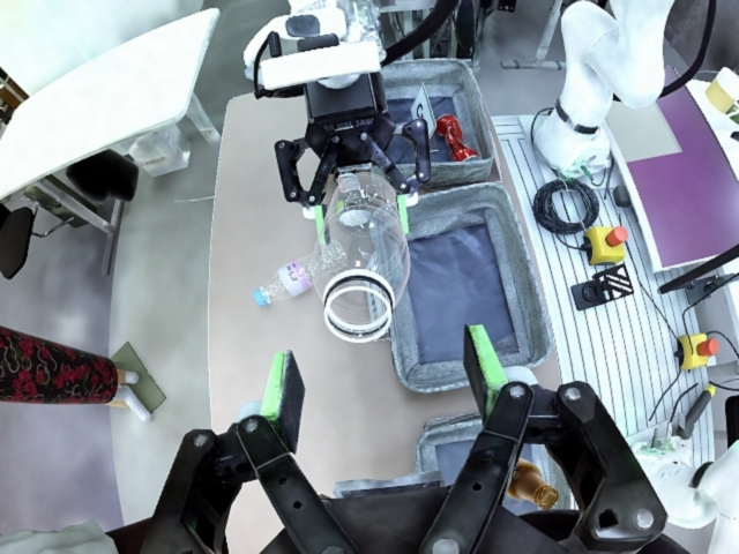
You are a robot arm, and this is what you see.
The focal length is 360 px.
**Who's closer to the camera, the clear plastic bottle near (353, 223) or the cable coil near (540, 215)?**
The clear plastic bottle.

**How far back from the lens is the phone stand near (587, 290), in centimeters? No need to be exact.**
71 centimeters, roughly.

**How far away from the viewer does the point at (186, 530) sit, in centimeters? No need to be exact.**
Around 7 centimeters.

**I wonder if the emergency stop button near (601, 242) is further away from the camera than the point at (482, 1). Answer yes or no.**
no

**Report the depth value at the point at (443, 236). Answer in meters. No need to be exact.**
Somewhere near 0.62 meters.

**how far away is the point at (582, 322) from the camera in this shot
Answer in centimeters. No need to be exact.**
Somewhere near 70 centimeters.

